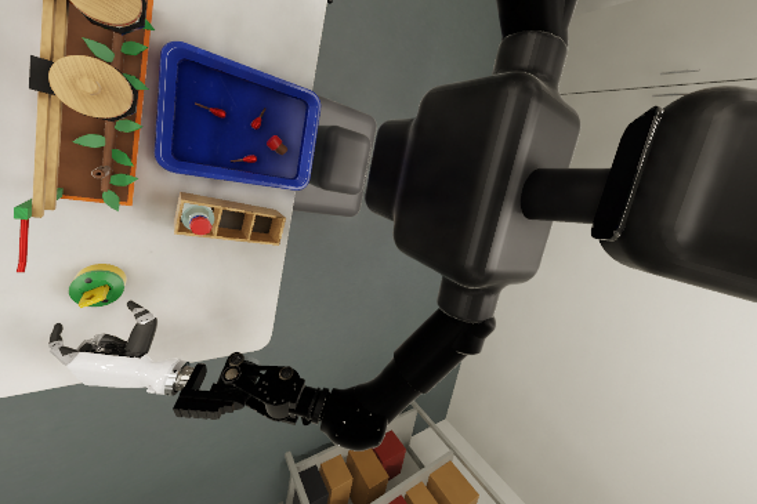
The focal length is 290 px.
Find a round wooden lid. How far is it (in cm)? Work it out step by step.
Position in the image: (86, 86)
Edge pixels: (78, 111), (102, 62)
Span in the image = √((102 - 78)² + (111 - 62)²) = 55 px
True span ≈ 6.1 cm
Distance from the camera = focal length · true span / span in the image = 290 · 6.1 / 55 = 32.2 cm
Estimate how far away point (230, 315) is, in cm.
69.1
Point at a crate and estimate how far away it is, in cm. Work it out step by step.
Position in the image: (228, 218)
Edge pixels: (226, 240), (233, 201)
Span in the image = √((233 - 226)² + (240 - 201)²) = 40 px
True span ≈ 8.1 cm
Distance from the camera = focal length · true span / span in the image = 290 · 8.1 / 40 = 58.7 cm
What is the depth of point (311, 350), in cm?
171.7
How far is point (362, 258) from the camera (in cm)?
176.6
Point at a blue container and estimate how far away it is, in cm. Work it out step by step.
Position in the image: (210, 151)
Edge pixels: (226, 180), (243, 65)
Span in the image = √((243 - 226)² + (180 - 65)²) = 116 px
True span ≈ 22.4 cm
Distance from the camera = focal length · true span / span in the image = 290 · 22.4 / 116 = 56.0 cm
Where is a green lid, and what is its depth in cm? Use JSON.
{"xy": [113, 283], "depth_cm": 51.1}
